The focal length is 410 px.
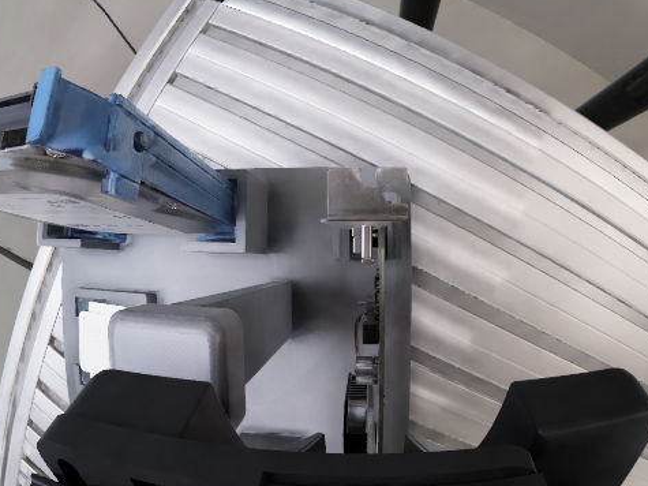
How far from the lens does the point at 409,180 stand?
0.215m

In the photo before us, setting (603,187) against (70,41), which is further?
(70,41)

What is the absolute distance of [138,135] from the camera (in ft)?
0.322

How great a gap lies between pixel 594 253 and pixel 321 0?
0.233 metres

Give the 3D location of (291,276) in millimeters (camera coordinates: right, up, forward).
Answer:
(-18, -18, 217)

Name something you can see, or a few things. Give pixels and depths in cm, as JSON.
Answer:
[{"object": "graphics card", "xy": [359, 426], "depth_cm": 14.2}, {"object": "hard drive", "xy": [120, 153], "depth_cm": 9.1}]

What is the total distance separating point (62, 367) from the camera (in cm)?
23.7

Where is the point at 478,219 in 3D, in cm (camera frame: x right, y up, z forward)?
(8.6, 1.3, 21.6)

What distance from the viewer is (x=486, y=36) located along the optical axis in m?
0.867

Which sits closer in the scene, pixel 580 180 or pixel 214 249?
pixel 214 249

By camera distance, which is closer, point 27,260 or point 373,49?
point 373,49

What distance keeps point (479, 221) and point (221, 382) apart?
7.25 inches

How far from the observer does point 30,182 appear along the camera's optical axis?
0.095m

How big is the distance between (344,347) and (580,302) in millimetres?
143

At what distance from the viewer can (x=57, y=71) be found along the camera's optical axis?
2.53 inches

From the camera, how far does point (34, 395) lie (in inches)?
9.41

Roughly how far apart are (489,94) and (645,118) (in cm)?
99.7

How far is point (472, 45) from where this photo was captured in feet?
2.852
